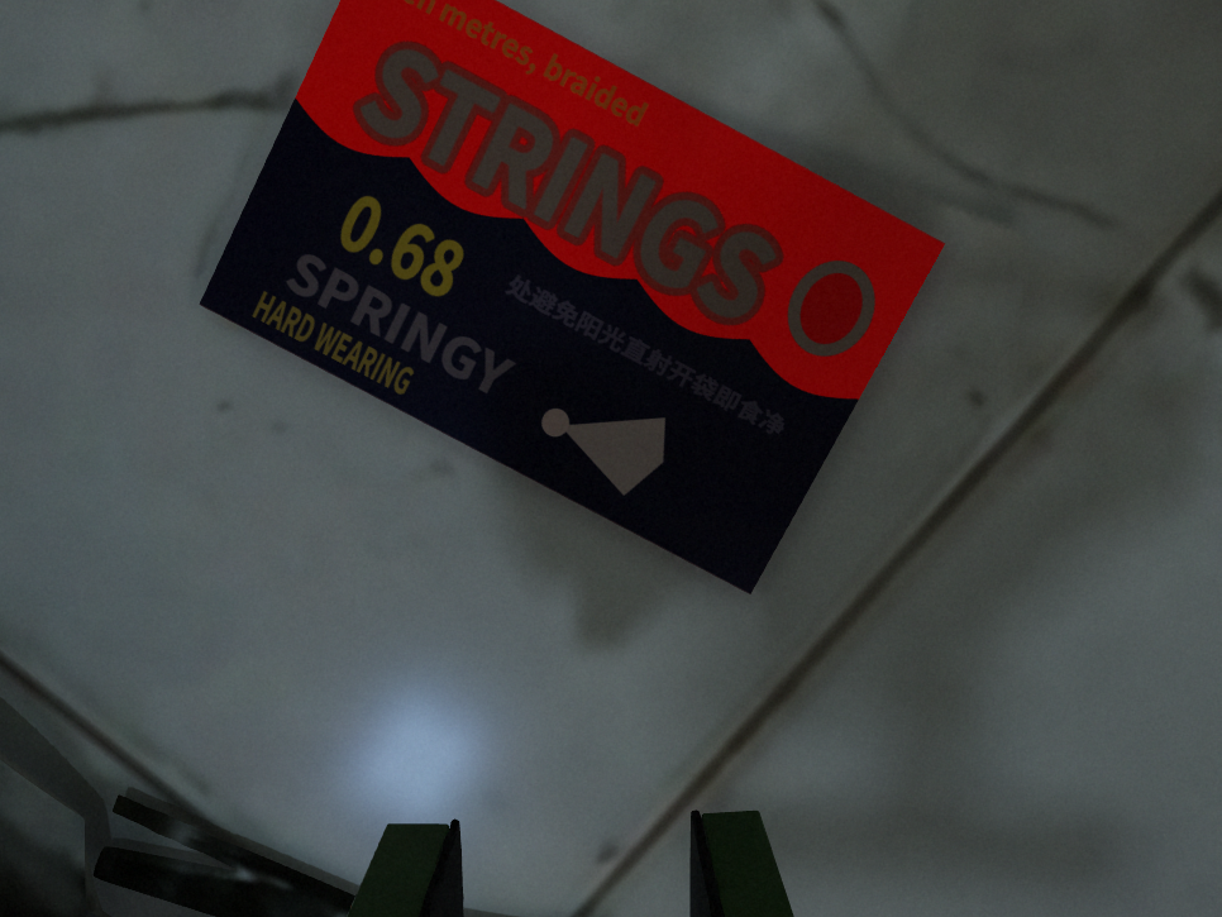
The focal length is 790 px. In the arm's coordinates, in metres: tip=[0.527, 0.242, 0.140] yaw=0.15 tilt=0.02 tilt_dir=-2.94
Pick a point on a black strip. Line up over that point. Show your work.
Black strip: pixel (248, 898)
Going straight down, the gripper lands at: (580, 726)
Gap right in the image ~ -0.074 m
Gap up in the image ~ -0.038 m
Image right, in the arm's axes = (cos(yaw), sin(yaw)) = (cos(0.15), sin(0.15)) = (0.989, 0.149)
Image up, in the arm's axes = (-sin(yaw), cos(yaw)) = (-0.149, 0.989)
Move = gap right * image right + gap up * image up = -0.074 * (0.989, 0.149) + (-0.038) * (-0.149, 0.989) = (-0.068, -0.049) m
New position = tip + move = (0.527, 0.242) + (-0.068, -0.049) = (0.459, 0.193) m
Length of the move = sqrt((-0.068)**2 + (-0.049)**2) = 0.084 m
Lined up to begin with (within 0.02 m)? 0.084 >= 0.02, so no
